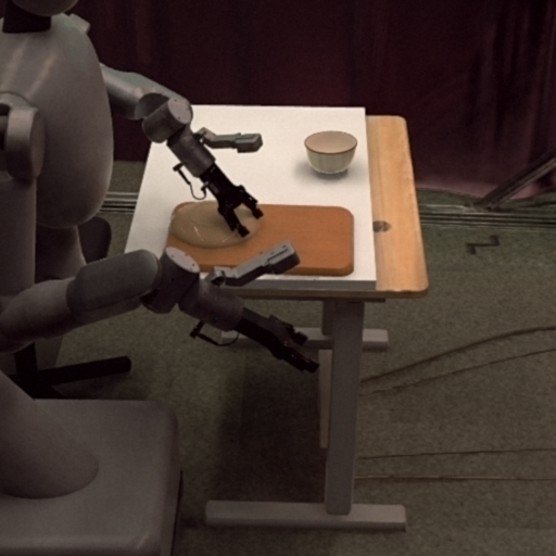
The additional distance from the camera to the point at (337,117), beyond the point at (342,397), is 44 centimetres.
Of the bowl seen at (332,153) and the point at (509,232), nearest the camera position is the bowl seen at (332,153).
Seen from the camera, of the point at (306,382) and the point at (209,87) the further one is the point at (209,87).
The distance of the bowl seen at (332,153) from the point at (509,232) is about 132 centimetres.
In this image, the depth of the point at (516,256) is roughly 387 centimetres.
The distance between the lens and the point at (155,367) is 336 centimetres.
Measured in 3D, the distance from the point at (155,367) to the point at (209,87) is 119 centimetres.
